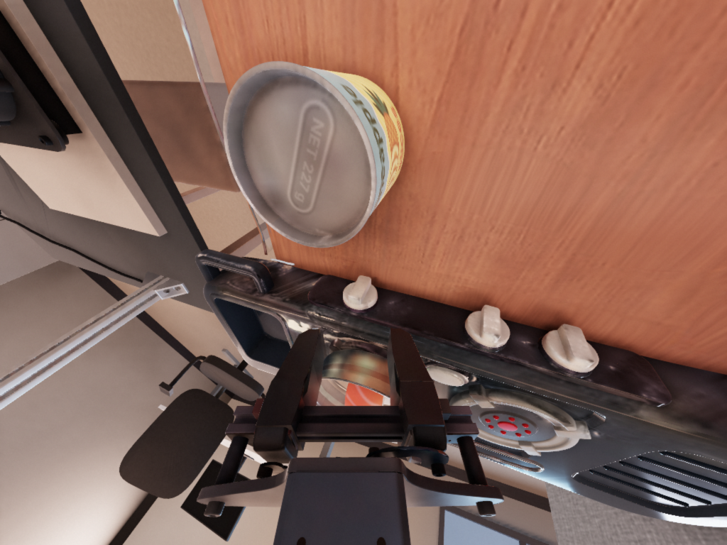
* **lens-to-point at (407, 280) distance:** 174 mm
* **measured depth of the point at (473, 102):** 99 mm
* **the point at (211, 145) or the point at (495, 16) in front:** the point at (495, 16)
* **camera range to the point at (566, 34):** 80 mm
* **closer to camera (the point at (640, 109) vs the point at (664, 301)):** the point at (640, 109)
